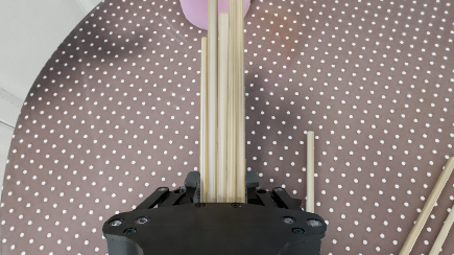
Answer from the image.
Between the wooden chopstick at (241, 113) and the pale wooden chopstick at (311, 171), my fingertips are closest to the wooden chopstick.
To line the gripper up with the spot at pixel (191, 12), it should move 4 cm left and 14 cm up.
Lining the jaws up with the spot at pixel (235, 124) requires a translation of 1 cm right and 4 cm up.
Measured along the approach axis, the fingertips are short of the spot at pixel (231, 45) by 2 cm.
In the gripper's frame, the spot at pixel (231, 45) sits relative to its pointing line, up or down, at 9 cm up.
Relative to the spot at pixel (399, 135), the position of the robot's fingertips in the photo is lower.
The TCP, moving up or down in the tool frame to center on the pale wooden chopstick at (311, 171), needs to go 2 cm down.
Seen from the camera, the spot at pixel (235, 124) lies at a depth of 18 cm.
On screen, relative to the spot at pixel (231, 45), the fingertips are lower.
